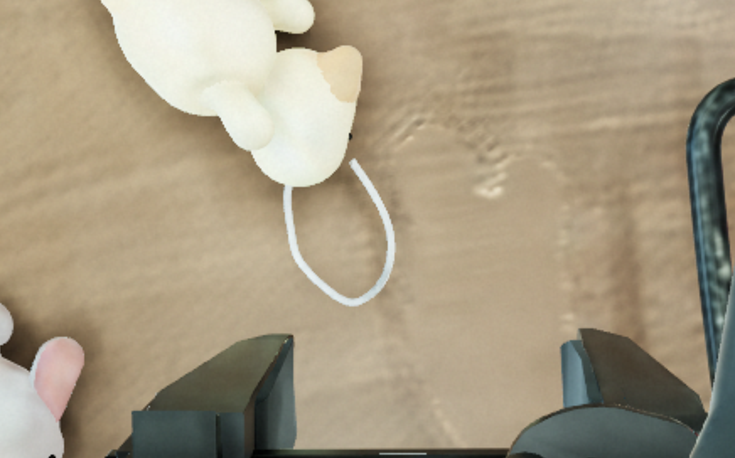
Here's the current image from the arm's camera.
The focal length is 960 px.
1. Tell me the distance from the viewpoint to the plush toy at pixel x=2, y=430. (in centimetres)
About 25.6 cm from the camera.
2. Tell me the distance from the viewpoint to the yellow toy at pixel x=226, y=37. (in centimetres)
About 23.5 cm from the camera.
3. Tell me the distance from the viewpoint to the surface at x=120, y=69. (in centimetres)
About 26.9 cm from the camera.
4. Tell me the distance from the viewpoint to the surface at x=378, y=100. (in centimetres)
About 26.6 cm from the camera.
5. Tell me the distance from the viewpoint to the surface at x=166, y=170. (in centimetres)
About 27.2 cm from the camera.
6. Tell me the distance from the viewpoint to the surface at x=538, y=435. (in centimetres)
About 13.3 cm from the camera.
